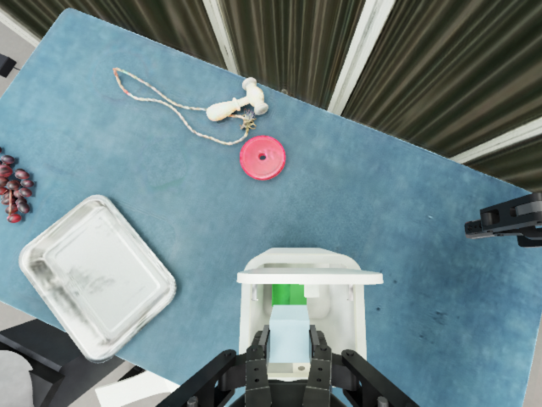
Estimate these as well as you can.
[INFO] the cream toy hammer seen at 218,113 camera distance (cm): 42
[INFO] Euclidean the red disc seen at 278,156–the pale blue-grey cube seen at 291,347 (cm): 33
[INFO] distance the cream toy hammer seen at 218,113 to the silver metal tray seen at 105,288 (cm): 40
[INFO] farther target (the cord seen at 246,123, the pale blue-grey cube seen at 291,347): cord
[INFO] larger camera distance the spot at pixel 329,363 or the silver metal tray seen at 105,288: silver metal tray seen at 105,288
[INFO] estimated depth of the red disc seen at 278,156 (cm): 41
